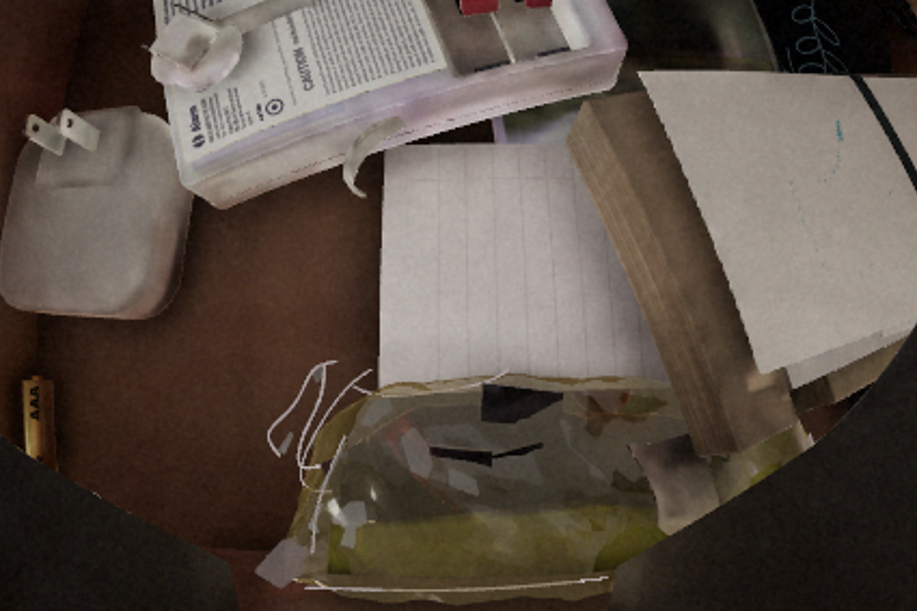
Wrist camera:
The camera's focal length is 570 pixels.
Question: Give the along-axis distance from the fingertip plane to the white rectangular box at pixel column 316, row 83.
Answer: Ignoring sideways offset, the white rectangular box at pixel column 316, row 83 is ahead of the fingertips along the gripper's pointing direction by 0.037 m.

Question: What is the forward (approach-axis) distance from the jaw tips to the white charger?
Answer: The approach depth from the fingertips to the white charger is about 0.046 m.

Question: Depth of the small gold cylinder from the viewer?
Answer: From the look of it, the small gold cylinder is 0.146 m from the camera.

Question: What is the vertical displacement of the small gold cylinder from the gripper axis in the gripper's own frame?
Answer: In the gripper frame, the vertical correction needed to align with the small gold cylinder is 0.011 m up.

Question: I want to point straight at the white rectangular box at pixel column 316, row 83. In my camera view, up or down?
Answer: For the fingers to point right at the white rectangular box at pixel column 316, row 83, the wrist-cam view says move up.

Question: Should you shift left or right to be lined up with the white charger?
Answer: The white charger is positioned to the gripper's left.

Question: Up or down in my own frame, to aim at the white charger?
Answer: In image space, the end effector points at the white charger after moving up.

